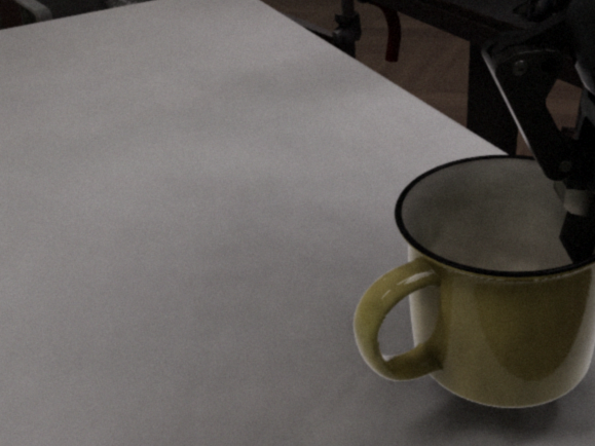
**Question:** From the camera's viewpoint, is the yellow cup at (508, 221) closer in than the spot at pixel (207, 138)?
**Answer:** Yep

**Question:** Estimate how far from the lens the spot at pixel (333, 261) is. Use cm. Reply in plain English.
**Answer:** The depth is 44.5 cm.

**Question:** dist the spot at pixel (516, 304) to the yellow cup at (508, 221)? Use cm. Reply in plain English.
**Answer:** They're about 8.4 cm apart.

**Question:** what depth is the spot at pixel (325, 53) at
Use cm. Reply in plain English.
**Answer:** 83.9 cm.

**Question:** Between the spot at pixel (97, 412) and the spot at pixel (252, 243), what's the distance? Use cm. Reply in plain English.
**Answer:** It's about 17.2 cm.

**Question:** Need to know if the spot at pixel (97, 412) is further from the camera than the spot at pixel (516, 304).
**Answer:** Yep

